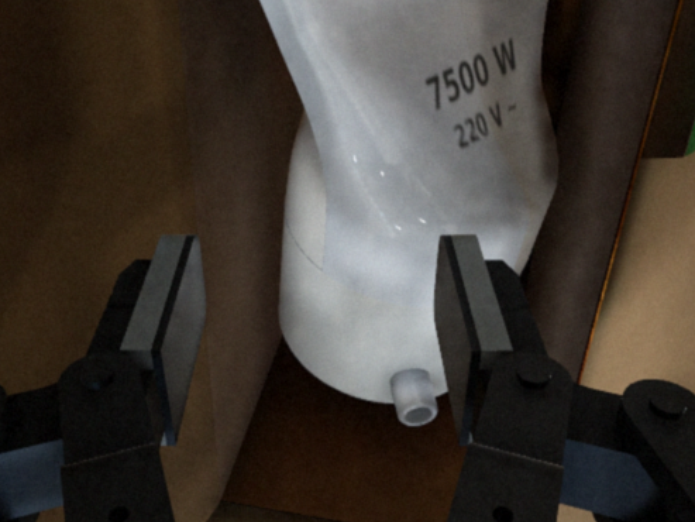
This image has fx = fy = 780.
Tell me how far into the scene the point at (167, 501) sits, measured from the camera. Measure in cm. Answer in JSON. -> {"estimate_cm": 9.3}
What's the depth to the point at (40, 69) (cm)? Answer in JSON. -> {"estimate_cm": 15.5}
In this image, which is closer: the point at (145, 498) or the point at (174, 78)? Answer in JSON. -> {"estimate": "point at (145, 498)"}
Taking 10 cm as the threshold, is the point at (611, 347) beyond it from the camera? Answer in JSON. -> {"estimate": true}
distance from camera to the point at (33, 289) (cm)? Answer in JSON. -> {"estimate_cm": 16.9}
